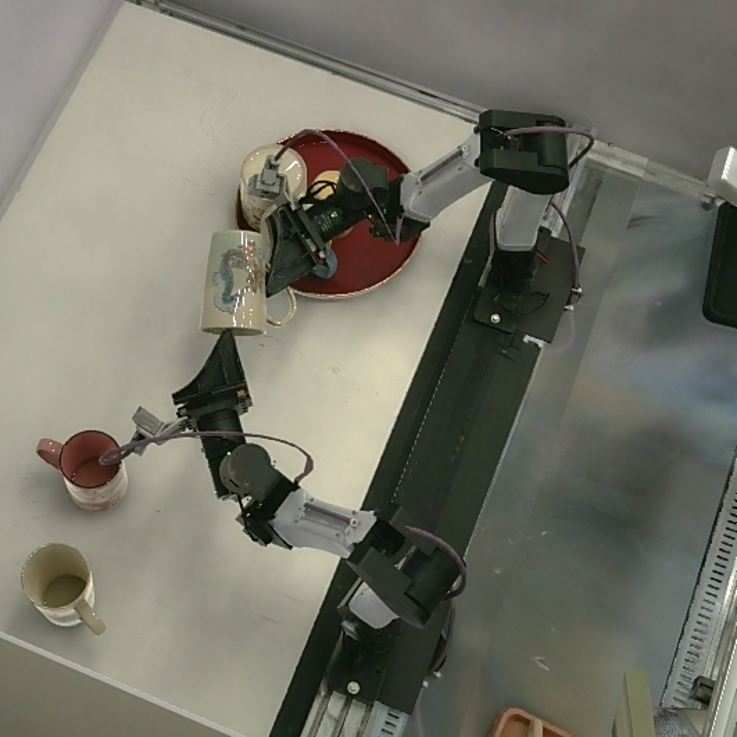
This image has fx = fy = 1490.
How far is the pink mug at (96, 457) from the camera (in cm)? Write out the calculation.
Physical size ~ 9.1 cm
Edge pixels: (65, 482), (116, 442)
Size in the image = sqrt((116 - 65)**2 + (482 - 442)**2) = 65 px
Distance from the camera = focal length * physical size / size in the image = 1490 * 9.1 / 65 = 208.6 cm
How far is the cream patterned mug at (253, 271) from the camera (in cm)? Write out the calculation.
Physical size ~ 15.2 cm
Edge pixels: (245, 335), (258, 233)
Size in the image = sqrt((258 - 245)**2 + (335 - 233)**2) = 103 px
Distance from the camera = focal length * physical size / size in the image = 1490 * 15.2 / 103 = 219.9 cm
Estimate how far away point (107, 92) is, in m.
2.501
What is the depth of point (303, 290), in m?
2.346
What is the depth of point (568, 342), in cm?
232.4
